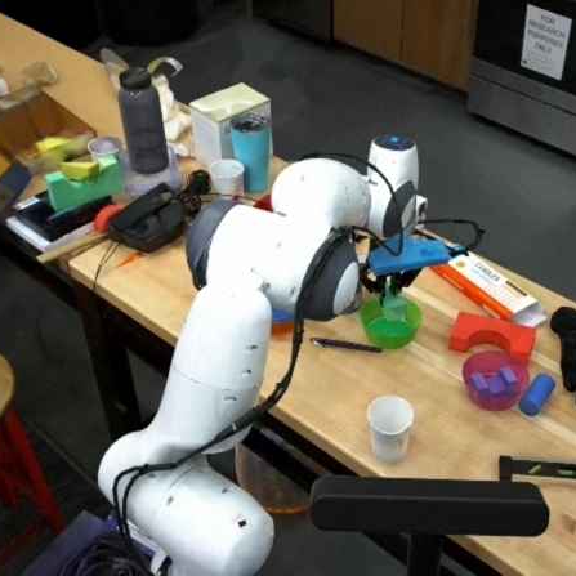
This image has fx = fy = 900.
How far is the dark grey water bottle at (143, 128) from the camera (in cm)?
202.7
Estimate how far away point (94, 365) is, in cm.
220.8
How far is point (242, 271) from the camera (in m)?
1.051
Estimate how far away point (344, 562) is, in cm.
249.9
